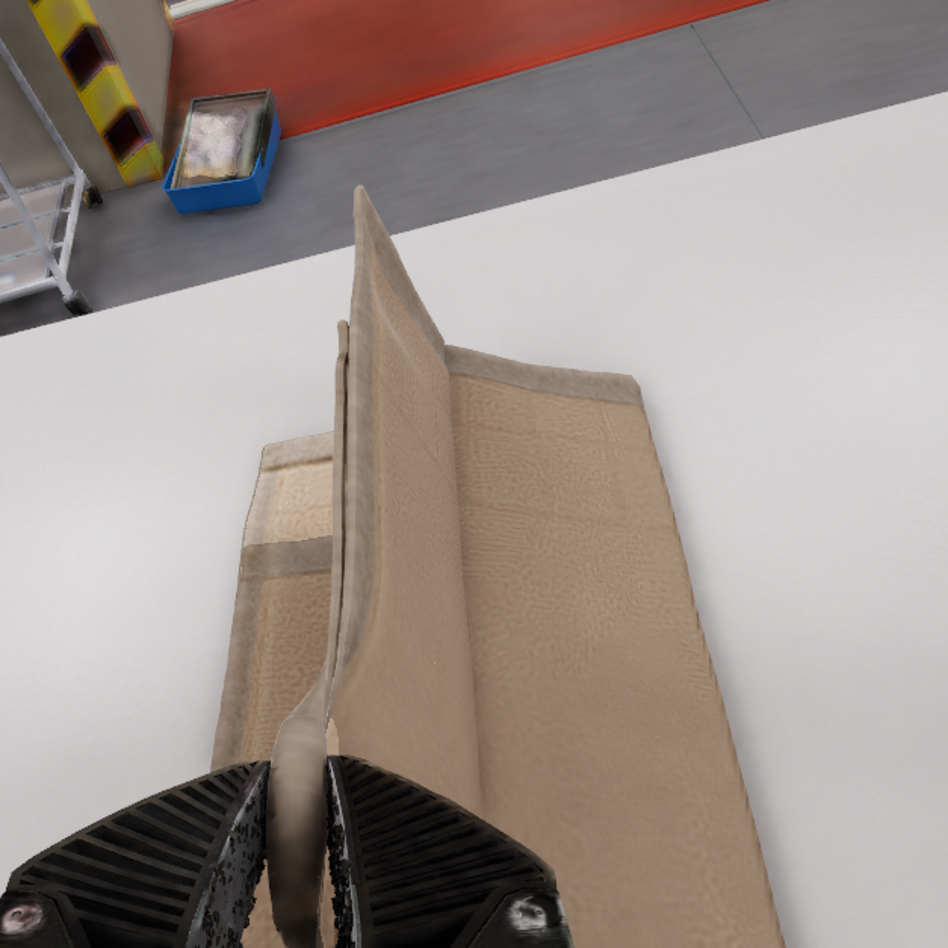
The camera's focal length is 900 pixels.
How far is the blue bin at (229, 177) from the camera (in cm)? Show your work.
Real size ≈ 25.4 cm
Opposite edges: (213, 95), (227, 208)
Apparent size = √((227 − 213)² + (208 − 95)²) = 114 px
Distance = focal length × real size ÷ apparent size = 900 × 25.4 ÷ 114 = 200.5 cm
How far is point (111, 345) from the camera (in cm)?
46.8
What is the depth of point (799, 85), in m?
1.731
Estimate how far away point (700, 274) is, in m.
0.398
